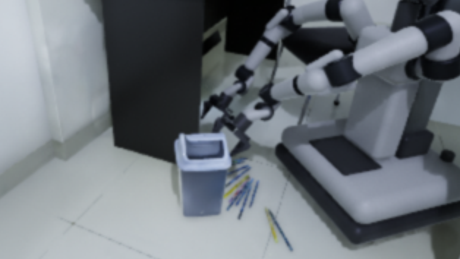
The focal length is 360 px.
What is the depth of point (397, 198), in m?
1.062
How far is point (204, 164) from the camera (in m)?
1.122
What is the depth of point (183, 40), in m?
1.231
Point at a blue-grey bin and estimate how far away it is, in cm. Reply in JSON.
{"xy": [201, 152], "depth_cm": 121.3}
